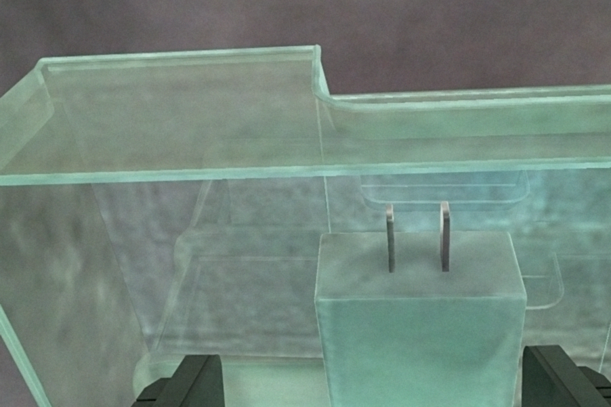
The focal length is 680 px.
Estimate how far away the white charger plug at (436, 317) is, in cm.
15.4
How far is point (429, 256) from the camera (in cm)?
16.2
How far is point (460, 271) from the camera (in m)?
0.16
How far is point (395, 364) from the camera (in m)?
0.17
